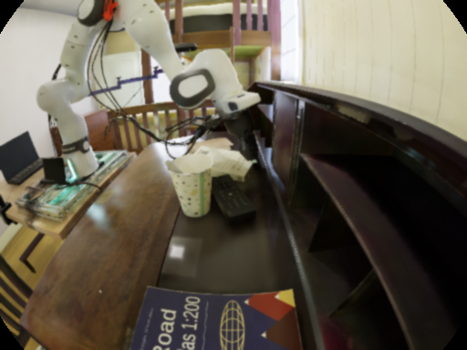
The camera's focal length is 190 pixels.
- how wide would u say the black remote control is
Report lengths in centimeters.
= 6.0
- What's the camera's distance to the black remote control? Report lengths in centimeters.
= 41.9
